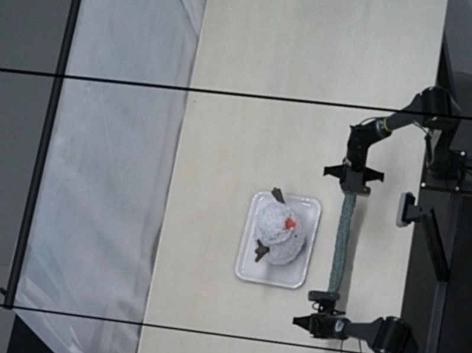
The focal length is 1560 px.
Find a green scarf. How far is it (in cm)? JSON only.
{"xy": [334, 274], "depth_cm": 420.4}
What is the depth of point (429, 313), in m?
4.995
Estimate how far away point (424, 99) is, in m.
3.900
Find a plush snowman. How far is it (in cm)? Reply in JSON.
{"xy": [282, 239], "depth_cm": 420.4}
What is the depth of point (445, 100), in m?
3.904
